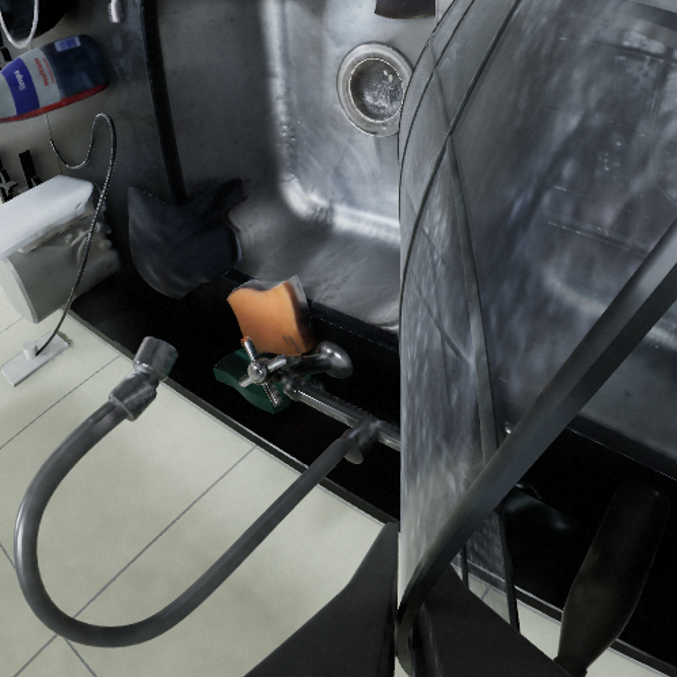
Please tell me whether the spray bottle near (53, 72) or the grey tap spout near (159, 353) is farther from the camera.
Looking at the spray bottle near (53, 72) and the grey tap spout near (159, 353), the one further back is the spray bottle.
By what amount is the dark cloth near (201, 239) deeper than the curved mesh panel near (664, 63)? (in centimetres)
Along the depth axis, the dark cloth near (201, 239) lies beyond the curved mesh panel near (664, 63) by 59.2 centimetres.
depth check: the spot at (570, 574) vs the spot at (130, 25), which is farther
Between the spot at (570, 574) and the spot at (130, 25), the one lying at greater depth is the spot at (130, 25).
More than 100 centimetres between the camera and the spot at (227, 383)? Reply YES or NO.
NO
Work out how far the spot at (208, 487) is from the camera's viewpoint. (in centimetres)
By my estimate, the spot at (208, 487) is 53.3 centimetres from the camera.
